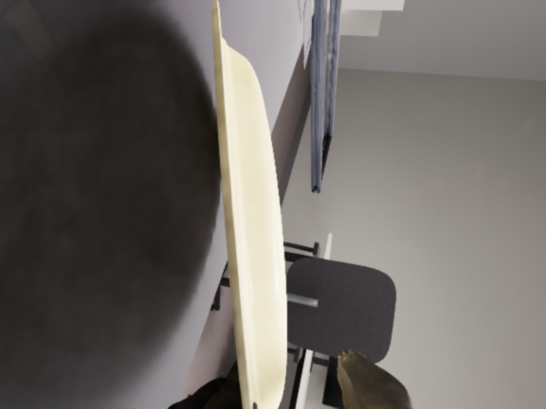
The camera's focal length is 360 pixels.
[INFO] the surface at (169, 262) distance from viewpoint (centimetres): 19
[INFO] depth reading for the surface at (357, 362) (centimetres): 10
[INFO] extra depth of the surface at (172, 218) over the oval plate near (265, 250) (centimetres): 10
